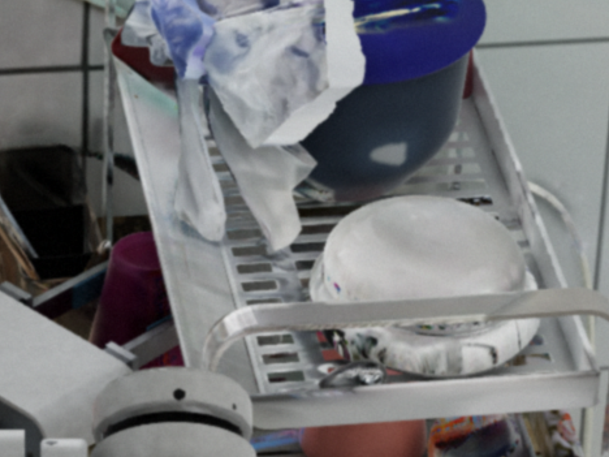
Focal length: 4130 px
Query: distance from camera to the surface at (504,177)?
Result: 2.86 meters.
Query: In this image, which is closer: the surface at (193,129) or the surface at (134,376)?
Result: The surface at (134,376).
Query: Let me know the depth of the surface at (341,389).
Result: 2.60 meters.
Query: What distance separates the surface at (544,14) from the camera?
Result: 3.07 meters.
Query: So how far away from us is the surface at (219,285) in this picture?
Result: 2.73 meters.
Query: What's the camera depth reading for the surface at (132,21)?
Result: 2.79 meters.
